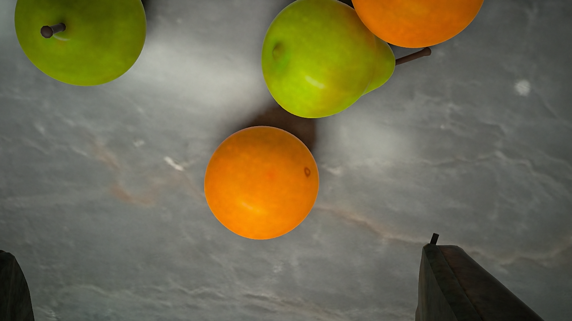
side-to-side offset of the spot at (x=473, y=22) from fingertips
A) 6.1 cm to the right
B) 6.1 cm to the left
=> A
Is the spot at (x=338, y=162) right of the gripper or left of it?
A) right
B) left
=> A
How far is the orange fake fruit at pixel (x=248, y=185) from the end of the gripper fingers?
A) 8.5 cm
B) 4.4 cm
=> A
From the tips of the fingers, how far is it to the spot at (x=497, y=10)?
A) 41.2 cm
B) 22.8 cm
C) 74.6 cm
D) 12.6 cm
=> D
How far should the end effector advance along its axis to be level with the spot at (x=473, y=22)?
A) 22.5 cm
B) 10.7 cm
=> B
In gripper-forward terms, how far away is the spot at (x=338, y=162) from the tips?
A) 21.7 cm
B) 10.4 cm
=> B
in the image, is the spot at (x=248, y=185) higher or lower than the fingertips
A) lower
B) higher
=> B
